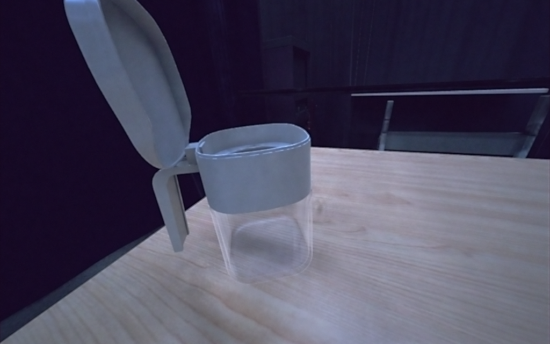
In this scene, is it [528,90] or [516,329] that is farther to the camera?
[528,90]

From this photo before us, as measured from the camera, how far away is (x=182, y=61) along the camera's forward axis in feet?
3.965

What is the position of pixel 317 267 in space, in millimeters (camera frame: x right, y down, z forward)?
(34, 77, 148)

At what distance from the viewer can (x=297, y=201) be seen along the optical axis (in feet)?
0.371

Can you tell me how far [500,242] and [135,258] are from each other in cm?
32.2

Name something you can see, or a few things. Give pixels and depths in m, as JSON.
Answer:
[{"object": "clear jar", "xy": [258, 239], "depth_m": 0.119}]

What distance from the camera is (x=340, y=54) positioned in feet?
4.861

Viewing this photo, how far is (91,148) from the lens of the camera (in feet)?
2.976

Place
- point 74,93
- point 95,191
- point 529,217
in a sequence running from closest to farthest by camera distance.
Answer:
1. point 529,217
2. point 74,93
3. point 95,191

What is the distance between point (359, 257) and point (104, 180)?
1254 mm

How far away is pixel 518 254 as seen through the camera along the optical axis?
5.63 inches

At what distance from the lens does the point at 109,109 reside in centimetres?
94.0

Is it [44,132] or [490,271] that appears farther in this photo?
[44,132]

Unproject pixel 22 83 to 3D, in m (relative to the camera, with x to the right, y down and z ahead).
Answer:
(-0.988, -0.347, 0.719)

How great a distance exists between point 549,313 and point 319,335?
0.446 ft

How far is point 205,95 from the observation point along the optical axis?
1.335 meters

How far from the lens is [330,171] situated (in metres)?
0.303

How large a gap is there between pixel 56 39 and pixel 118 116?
3.963ft
